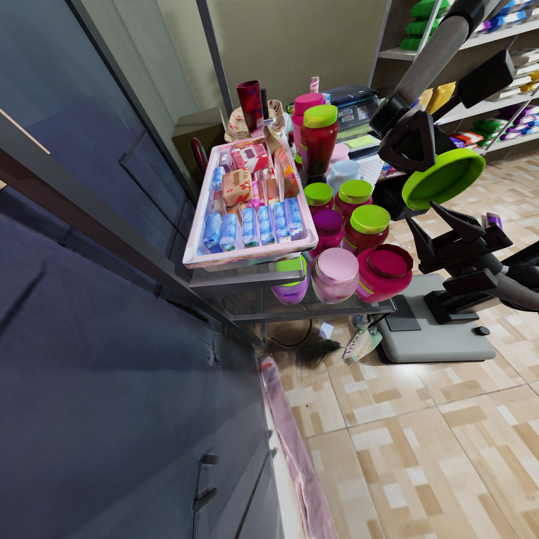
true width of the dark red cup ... 6.7 cm
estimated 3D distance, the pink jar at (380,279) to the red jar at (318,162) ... 38.1 cm
